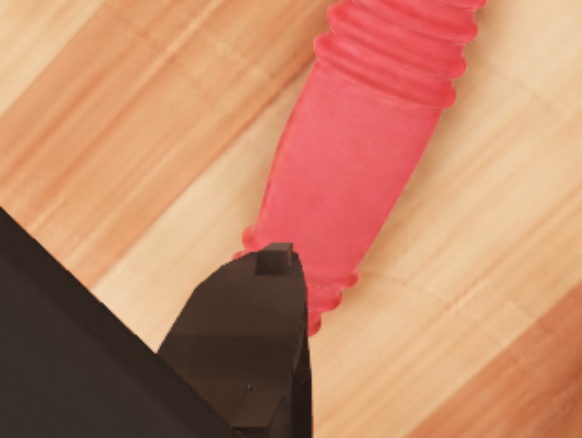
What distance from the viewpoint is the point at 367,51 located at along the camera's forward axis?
0.827 ft

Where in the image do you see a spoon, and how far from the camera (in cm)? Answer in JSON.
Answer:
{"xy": [357, 170], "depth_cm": 26.1}

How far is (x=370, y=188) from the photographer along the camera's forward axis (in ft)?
0.862

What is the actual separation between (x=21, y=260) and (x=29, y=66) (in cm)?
24.7

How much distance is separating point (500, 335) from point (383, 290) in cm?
2.2

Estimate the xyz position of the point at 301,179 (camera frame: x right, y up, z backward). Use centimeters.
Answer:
(0.2, 0.6, -26.3)

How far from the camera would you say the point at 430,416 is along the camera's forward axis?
0.299 m

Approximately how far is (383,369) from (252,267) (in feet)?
0.310

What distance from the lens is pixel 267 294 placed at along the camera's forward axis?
0.194 metres

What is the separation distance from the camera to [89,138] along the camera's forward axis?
0.905 ft

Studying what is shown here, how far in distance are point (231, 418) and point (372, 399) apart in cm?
13.1

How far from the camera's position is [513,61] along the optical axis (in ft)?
0.881

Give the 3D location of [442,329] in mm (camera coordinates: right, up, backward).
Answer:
(26, -19, -291)

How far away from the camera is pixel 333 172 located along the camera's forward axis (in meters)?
0.261

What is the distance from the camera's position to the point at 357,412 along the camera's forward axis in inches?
11.76
